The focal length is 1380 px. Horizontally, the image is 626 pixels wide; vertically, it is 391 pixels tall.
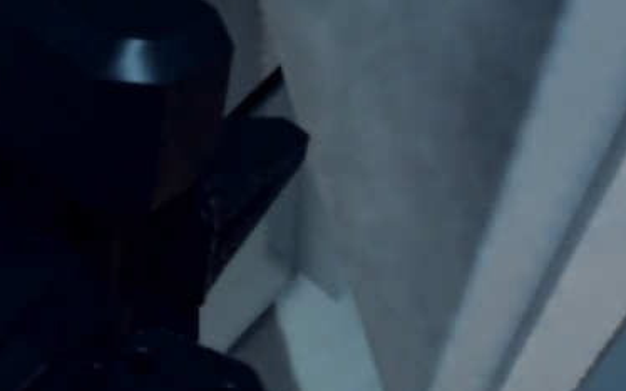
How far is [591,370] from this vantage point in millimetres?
569

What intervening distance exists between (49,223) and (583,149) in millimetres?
140

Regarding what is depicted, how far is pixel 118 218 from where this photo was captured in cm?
29.3

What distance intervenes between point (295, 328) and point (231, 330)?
9.2 centimetres

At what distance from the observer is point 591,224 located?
0.396m

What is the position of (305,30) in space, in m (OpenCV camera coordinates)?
(-0.003, -0.075, 0.626)

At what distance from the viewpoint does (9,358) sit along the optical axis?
277mm

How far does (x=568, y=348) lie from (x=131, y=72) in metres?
0.313

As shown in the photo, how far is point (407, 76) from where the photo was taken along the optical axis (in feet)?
1.446

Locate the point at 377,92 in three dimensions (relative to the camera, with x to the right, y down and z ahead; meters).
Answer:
(0.023, -0.037, 0.497)

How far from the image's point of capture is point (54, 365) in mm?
278

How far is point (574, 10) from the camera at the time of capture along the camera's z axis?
0.927 ft

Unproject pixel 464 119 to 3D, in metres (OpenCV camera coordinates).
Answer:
(0.042, -0.021, 0.384)

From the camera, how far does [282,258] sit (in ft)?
4.819

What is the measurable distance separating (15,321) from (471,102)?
0.143m

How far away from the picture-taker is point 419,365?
1.820 ft

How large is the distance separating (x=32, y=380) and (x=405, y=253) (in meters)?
0.264
